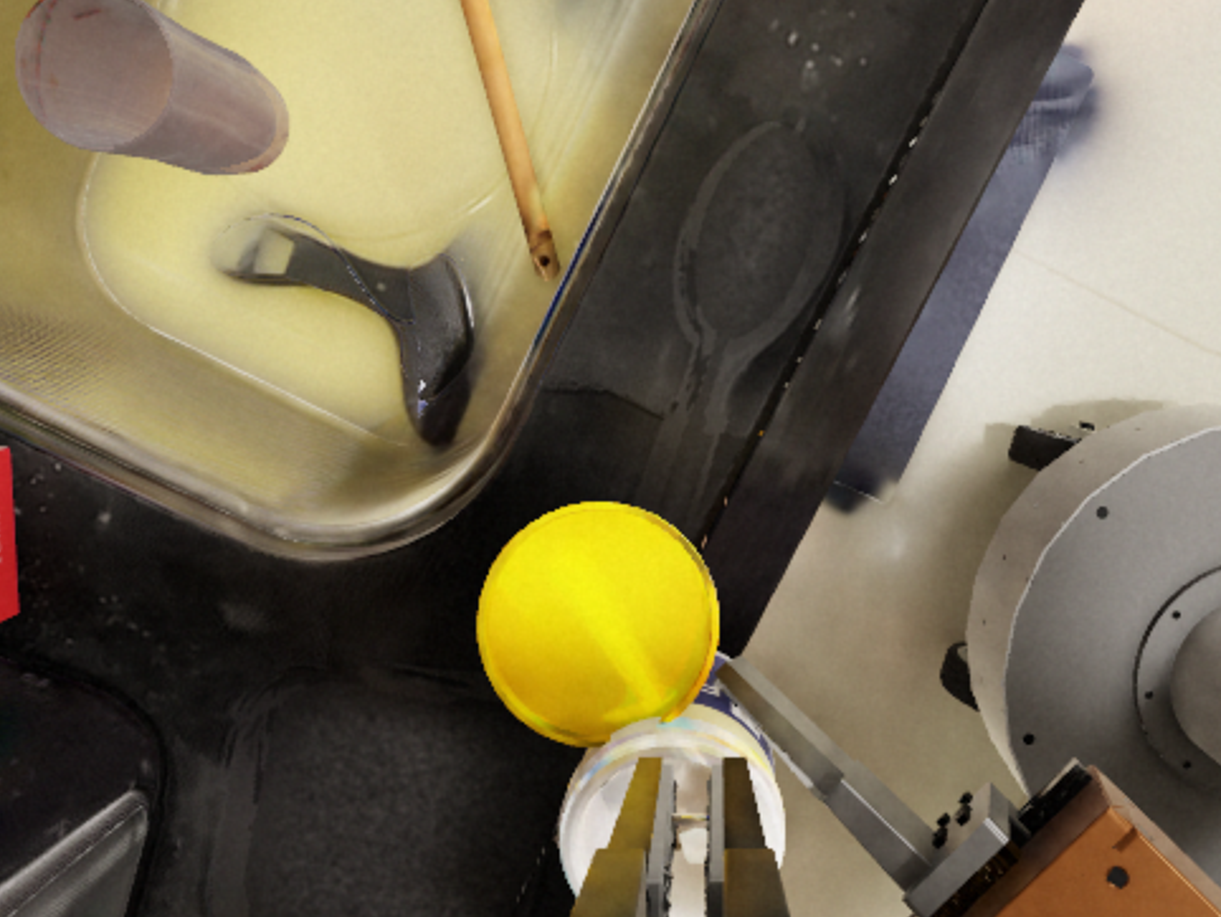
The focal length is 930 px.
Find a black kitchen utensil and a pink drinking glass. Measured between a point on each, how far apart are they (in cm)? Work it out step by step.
Black kitchen utensil: at (312, 252), depth ≈ 52.6 cm
Pink drinking glass: at (97, 44), depth ≈ 43.8 cm
Offset in the image plane ≈ 10.3 cm
Depth offset = 52.6 - 43.8 = 8.8 cm
Distance = sqrt(offset in the image plane^2 + depth offset^2) = sqrt(10.3^2 + 8.8^2) = 13.5 cm
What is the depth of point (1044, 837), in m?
0.22
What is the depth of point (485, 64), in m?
0.51
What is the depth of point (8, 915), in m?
0.32
